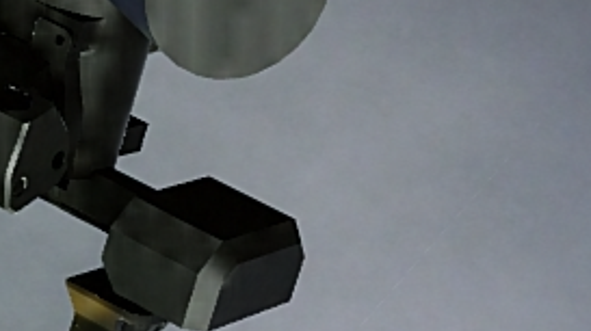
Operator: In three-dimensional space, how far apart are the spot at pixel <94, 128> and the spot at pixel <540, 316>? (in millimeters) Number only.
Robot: 209
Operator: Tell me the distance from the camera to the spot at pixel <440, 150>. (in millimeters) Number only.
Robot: 945
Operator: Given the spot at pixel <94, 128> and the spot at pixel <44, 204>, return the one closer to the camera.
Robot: spot at pixel <94, 128>
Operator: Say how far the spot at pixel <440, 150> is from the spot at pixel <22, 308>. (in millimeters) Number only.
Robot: 181
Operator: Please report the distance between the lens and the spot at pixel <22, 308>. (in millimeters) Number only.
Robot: 871
